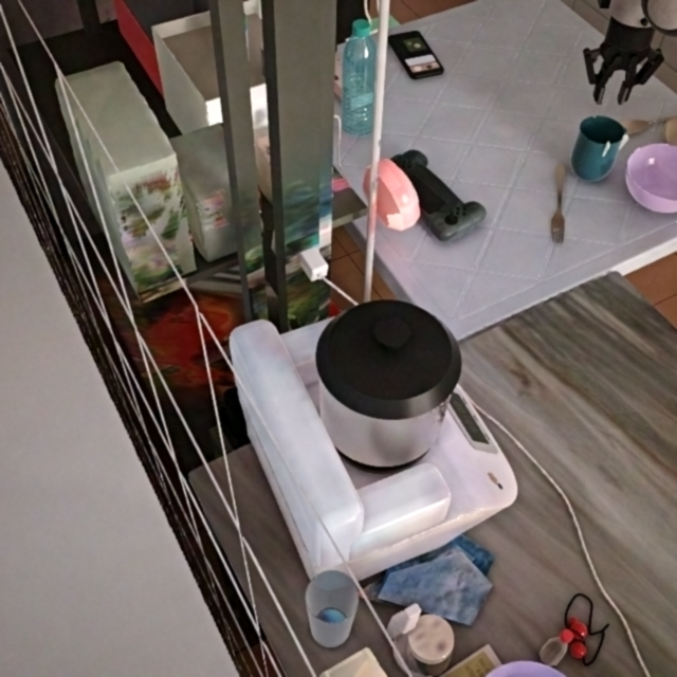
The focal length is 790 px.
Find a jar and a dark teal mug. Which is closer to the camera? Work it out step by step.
Jar: pixel (424, 644), depth ≈ 93.4 cm
Dark teal mug: pixel (590, 154), depth ≈ 145.8 cm
Compare the depths: 93.4 < 145.8
Answer: jar
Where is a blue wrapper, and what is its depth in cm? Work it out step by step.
Location: (462, 595)
Edge pixels: (402, 570), (487, 595)
Span in pixels = √((487 − 402)² + (595 − 570)²) = 89 px
Physical span ≈ 11.6 cm
Depth = focal length × physical span ÷ span in pixels = 790 × 11.6 ÷ 89 = 103.0 cm
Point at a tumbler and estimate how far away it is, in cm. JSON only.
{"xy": [340, 601], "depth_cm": 99.1}
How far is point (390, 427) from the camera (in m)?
0.88
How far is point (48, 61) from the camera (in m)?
1.57
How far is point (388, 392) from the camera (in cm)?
85.6
